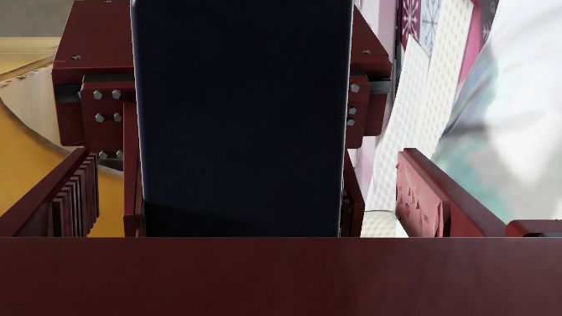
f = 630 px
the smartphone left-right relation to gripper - Left
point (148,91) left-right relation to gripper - Left
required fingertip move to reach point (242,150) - 0.1 cm left, 0.4 cm up, 2.3 cm forward
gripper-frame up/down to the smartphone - 2.5 cm up
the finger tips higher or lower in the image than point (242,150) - Lower
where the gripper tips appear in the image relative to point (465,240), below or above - Above
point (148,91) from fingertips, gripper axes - 3.3 cm left, 2.5 cm up, 1.9 cm forward
